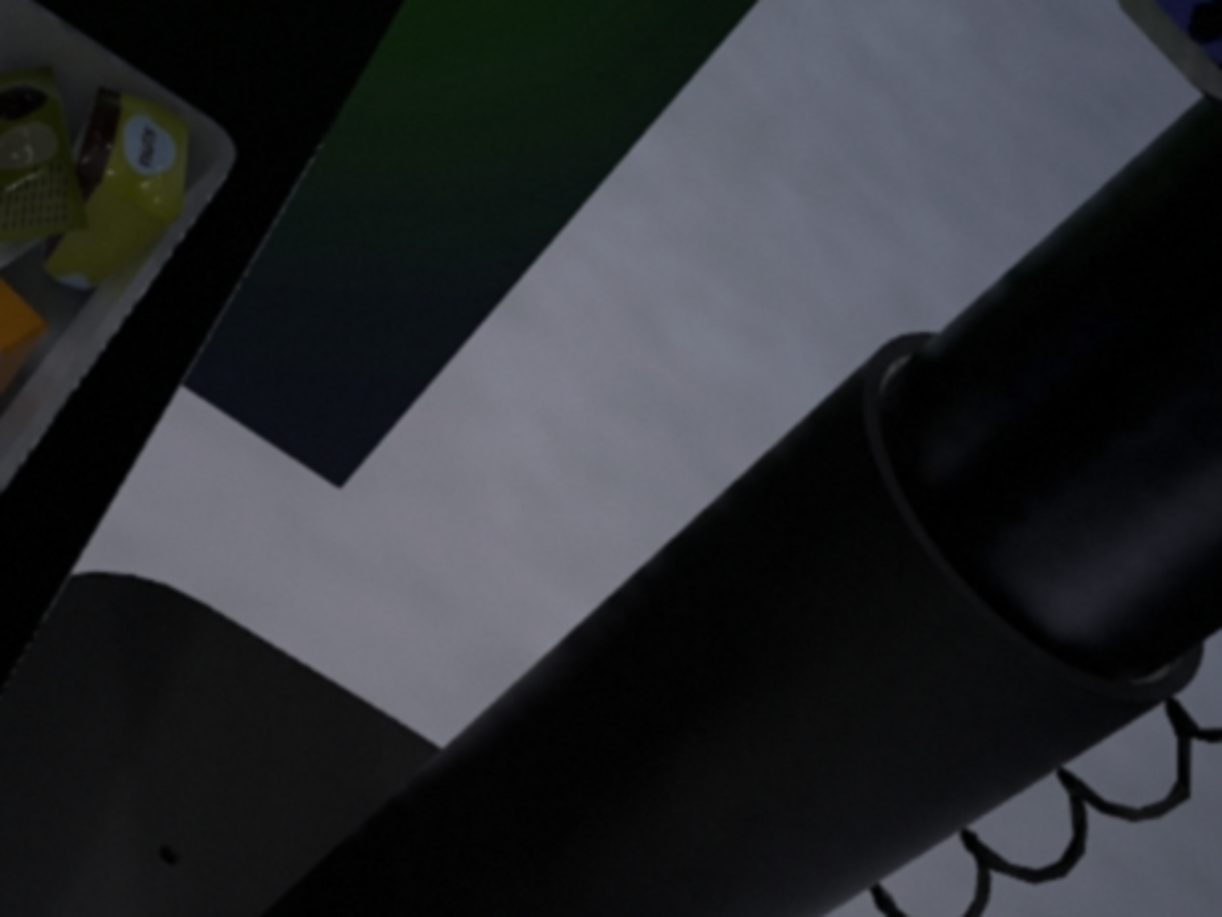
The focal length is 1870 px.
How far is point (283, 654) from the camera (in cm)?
124.3
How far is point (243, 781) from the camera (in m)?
1.17
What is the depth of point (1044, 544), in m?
0.59
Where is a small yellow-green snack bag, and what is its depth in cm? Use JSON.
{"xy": [143, 143], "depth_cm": 79.9}
